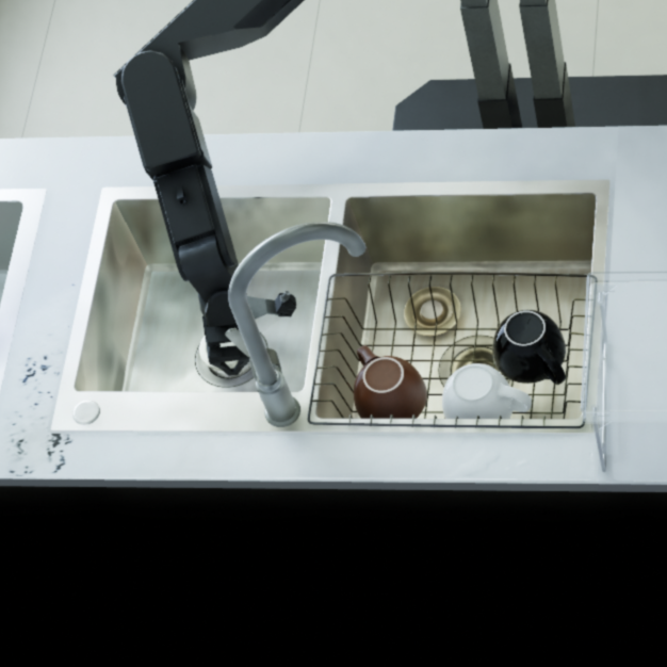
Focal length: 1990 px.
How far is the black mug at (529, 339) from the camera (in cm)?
283.5
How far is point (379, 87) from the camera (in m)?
4.152
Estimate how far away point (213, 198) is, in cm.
283.0
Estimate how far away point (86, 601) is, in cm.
315.9
